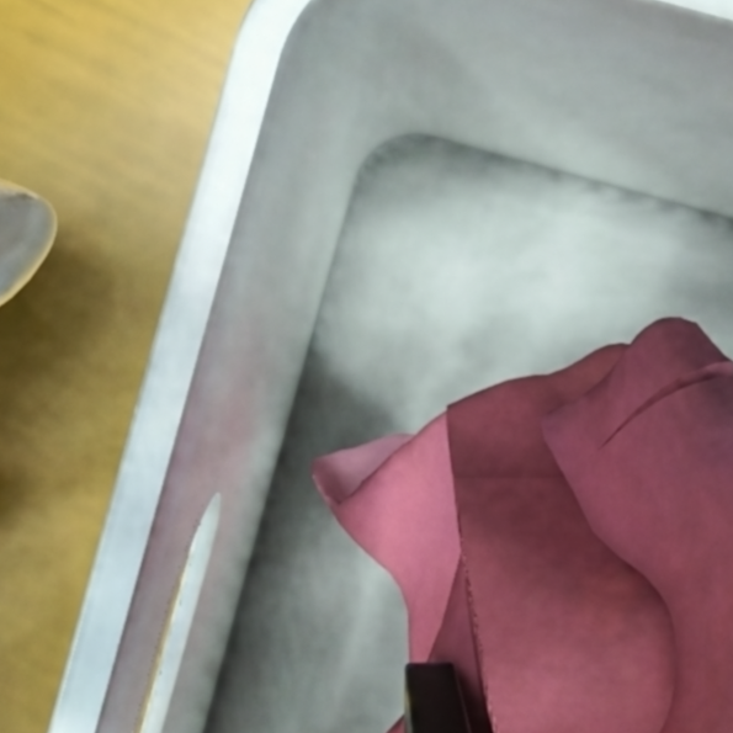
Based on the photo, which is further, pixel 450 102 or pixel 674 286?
pixel 674 286

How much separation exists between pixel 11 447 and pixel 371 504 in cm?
12.8

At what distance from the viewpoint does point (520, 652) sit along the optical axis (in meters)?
0.12

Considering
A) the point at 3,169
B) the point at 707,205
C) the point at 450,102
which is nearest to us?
the point at 450,102

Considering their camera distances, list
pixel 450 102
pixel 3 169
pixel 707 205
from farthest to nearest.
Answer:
pixel 3 169
pixel 707 205
pixel 450 102

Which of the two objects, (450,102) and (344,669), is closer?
(450,102)

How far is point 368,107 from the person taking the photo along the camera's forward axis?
0.23 meters

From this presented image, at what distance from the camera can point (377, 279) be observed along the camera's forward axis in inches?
11.89

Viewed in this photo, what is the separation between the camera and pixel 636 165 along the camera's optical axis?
25.5cm

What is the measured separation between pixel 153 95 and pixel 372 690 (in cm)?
17.5

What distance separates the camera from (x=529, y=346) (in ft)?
0.99

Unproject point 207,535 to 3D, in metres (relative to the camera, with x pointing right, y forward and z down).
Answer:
(-0.030, 0.214, 0.032)

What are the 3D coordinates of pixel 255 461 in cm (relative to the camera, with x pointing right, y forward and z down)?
(-2.5, 25.2, 2.1)

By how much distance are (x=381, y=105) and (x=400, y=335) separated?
8.0 centimetres

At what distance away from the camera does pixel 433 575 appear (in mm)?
217

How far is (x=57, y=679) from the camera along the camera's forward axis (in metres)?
0.32

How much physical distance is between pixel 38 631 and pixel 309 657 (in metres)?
0.08

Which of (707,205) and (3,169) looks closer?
(707,205)

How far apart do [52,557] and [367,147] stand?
14.5 cm

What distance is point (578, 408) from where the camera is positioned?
147 millimetres

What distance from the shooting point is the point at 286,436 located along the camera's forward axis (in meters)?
0.31

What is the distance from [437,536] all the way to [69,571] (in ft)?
0.46

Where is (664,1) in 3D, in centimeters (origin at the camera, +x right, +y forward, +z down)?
(3.7, 13.8, -4.6)
